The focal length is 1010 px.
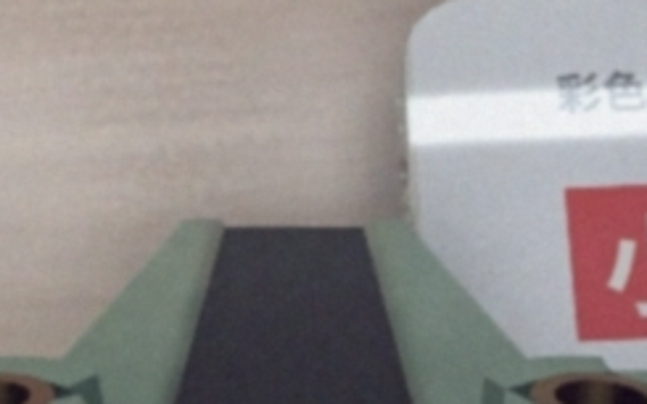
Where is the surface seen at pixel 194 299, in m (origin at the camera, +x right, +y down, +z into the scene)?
(-0.010, 0.007, 0.074)

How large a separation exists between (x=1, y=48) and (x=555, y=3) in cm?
6.3

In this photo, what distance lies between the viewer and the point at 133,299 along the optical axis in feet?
0.238

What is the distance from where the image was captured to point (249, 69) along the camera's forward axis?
0.119 m

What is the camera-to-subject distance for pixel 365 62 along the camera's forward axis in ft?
0.390

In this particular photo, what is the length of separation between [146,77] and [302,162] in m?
0.021

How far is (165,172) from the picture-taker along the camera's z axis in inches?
4.55

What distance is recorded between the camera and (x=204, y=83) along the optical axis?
118 mm

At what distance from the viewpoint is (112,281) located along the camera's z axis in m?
0.112

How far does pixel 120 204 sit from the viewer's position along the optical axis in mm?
115

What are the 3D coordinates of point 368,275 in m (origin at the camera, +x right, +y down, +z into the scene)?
(0.004, 0.006, 0.082)

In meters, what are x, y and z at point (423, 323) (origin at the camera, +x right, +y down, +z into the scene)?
(0.007, 0.008, 0.068)

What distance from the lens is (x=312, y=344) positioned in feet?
0.217

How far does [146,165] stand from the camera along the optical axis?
116 mm
